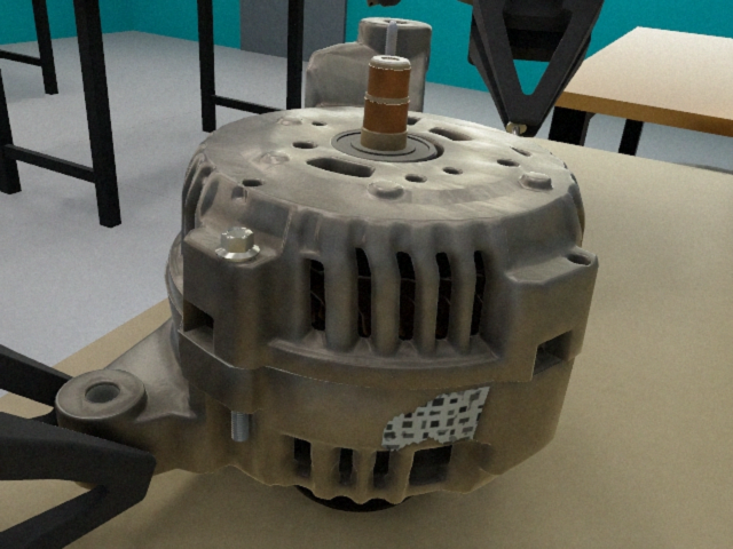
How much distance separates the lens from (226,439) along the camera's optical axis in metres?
0.197

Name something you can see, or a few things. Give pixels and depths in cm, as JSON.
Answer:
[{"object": "through bolt", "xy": [237, 244], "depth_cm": 15.7}, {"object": "grey alternator", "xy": [404, 435], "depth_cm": 17.5}, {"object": "alternator housing", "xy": [259, 165], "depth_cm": 18.3}]

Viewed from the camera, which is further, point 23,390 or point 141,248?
point 141,248

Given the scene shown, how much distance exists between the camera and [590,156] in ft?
2.226

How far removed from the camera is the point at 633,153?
6.717 ft

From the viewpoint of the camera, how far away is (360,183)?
0.565 ft

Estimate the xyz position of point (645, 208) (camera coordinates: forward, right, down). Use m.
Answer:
(0.550, 0.230, -0.054)

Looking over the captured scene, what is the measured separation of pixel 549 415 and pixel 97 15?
2.070m

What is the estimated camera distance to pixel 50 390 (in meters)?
0.203

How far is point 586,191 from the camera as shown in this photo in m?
0.578

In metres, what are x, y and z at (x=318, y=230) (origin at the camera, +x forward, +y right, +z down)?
(0.158, -0.011, -0.010)

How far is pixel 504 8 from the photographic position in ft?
1.149

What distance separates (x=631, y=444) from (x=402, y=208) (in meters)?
0.182

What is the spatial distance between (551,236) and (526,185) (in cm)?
1.8

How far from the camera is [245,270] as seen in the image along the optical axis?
157 mm

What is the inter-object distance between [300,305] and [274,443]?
0.048 meters

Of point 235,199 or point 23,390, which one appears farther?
point 23,390

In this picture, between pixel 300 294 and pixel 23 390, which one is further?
pixel 23 390
